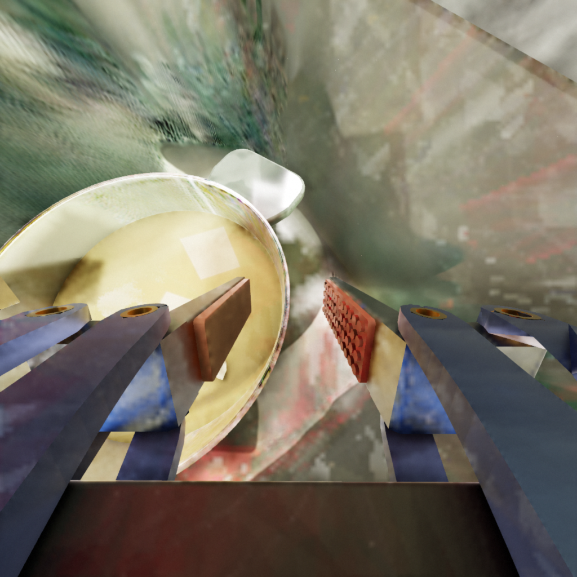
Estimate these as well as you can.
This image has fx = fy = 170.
In the pointing direction, the distance still to close between the jaws and the point at <262, 31> is 1.9 in.
Judging by the wrist camera, the tool tip reaches alignment with the point at <31, 245> by moving up.
To line the gripper up with the point at <287, 263> in its own frame, it must move 0.3 in up.
The remaining forward travel before the fingers are even with the point at <287, 263> is 3.9 in.
Seen from the hand camera, aiming at the point at <262, 31> calls for a shift up.
